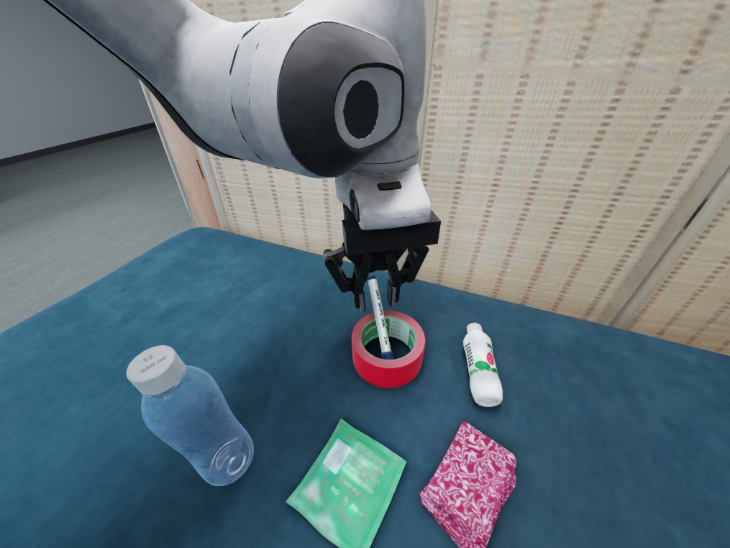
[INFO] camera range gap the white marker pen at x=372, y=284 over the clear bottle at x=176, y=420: 208 millimeters
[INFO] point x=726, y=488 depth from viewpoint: 296 millimeters
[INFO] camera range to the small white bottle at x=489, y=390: 348 millimeters
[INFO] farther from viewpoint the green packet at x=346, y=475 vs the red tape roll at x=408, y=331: the red tape roll
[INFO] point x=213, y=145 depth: 241 millimeters
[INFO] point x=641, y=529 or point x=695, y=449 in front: point x=641, y=529
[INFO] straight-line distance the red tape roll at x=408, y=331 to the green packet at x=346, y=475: 194 millimeters
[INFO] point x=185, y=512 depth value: 291 millimeters
